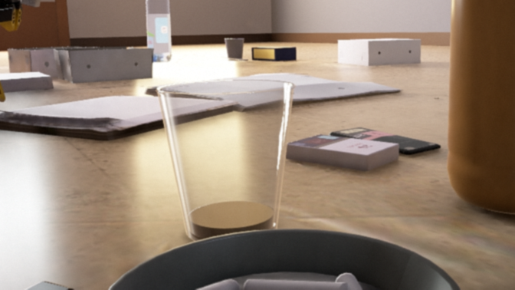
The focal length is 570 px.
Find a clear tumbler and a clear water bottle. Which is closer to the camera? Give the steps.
Clear tumbler: at (229, 141), depth ≈ 30.8 cm
Clear water bottle: at (155, 9), depth ≈ 218.6 cm
Depths: 30.8 < 218.6
Closer: clear tumbler
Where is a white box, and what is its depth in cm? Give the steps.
Location: (354, 54)
Edges: (338, 53), (420, 50)
Size in pixels = √((420 − 338)² + (53 − 50)²) = 82 px
True size ≈ 27.8 cm
Depth = focal length × true size ÷ size in pixels = 570 × 27.8 ÷ 82 = 193.2 cm
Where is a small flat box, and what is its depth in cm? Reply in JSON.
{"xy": [365, 156], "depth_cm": 49.1}
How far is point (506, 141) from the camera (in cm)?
35.6
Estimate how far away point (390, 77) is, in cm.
138.5
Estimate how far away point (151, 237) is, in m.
0.348
